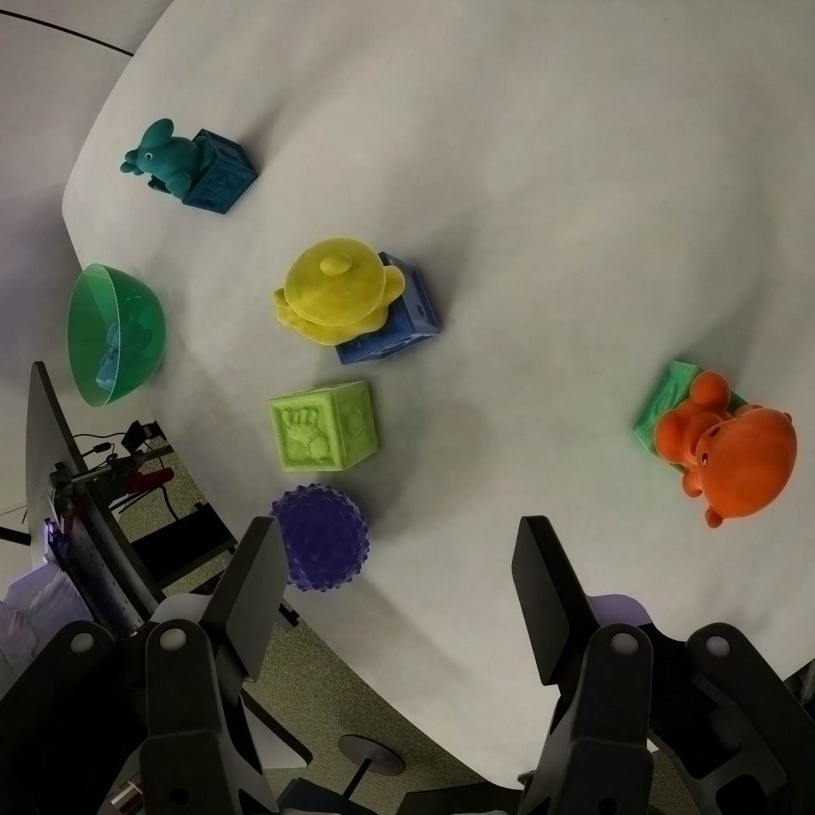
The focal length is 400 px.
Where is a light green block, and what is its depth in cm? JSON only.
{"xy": [335, 430], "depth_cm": 25.5}
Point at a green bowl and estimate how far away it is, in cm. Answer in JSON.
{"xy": [108, 301], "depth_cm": 37.1}
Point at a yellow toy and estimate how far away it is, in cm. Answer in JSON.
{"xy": [339, 291], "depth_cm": 15.8}
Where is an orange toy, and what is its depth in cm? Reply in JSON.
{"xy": [765, 445], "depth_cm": 10.6}
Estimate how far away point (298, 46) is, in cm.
27.1
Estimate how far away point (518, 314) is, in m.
0.25
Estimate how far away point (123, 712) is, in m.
0.05
